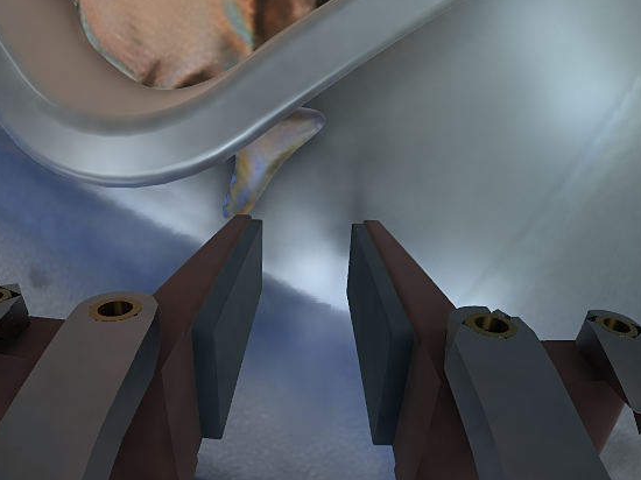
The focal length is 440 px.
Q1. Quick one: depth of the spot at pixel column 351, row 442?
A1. Roughly 14.5 cm

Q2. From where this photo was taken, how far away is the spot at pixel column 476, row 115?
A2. Roughly 11.7 cm

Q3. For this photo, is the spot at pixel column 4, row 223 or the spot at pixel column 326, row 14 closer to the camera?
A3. The spot at pixel column 326, row 14

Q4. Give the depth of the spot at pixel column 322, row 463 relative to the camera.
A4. Roughly 14.8 cm

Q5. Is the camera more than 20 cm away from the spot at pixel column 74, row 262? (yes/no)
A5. No

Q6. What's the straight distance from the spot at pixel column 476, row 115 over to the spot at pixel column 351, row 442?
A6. Roughly 11.7 cm

